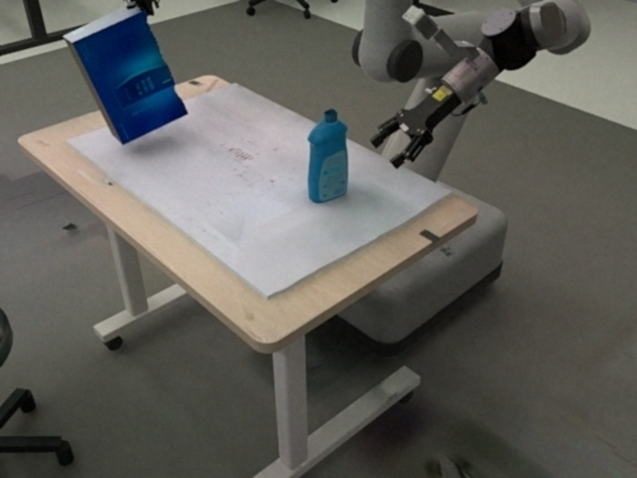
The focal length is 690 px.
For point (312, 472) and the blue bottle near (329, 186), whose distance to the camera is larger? point (312, 472)
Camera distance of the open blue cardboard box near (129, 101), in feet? 5.0
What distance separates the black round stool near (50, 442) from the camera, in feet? 5.5
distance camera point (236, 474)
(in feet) 5.5
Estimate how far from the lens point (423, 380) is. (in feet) 6.3
